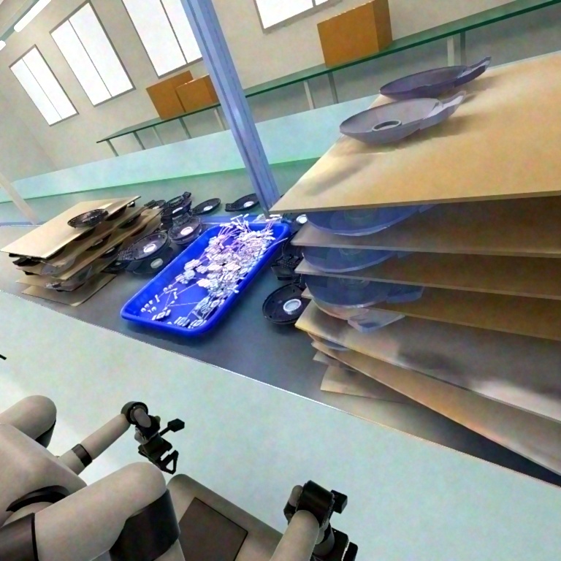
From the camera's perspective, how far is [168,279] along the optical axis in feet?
2.743

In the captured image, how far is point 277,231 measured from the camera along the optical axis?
2.739 ft

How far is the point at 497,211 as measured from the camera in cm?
27.4

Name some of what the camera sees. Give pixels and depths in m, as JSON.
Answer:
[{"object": "cardboard", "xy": [46, 240], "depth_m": 0.971}]

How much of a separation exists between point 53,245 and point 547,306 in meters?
1.051

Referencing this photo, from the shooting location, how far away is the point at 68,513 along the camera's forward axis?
1.337ft

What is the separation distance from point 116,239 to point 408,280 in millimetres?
942

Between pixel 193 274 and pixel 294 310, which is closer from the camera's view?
pixel 294 310

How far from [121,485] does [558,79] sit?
70.3 cm

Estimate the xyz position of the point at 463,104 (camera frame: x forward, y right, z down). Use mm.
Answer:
(387, 212, -203)

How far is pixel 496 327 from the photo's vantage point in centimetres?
27.8

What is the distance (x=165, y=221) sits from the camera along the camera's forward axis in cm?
107.5

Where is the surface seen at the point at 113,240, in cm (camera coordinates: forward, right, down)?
(100.4, -50.1, -12.0)

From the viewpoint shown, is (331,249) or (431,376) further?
(331,249)

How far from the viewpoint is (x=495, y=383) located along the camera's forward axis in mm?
278

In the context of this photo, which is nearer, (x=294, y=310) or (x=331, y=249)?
(x=331, y=249)

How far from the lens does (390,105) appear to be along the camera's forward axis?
0.416m

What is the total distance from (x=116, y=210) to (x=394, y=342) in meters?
0.907
